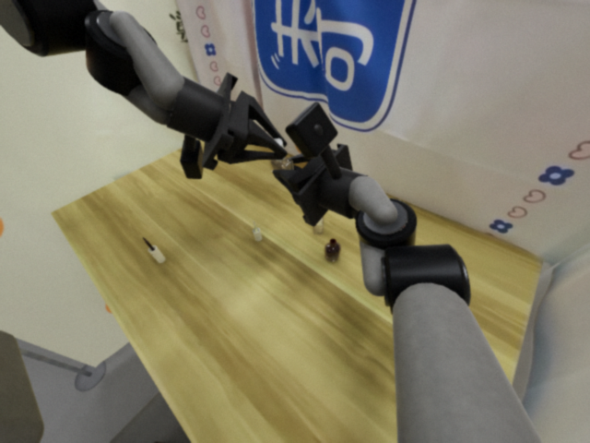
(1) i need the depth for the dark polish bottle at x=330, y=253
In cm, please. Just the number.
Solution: 47.1
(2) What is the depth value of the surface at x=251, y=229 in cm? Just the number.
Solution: 57.3
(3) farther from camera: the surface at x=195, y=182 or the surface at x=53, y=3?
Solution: surface at x=195, y=182
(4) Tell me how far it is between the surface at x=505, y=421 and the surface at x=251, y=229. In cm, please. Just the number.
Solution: 51.3
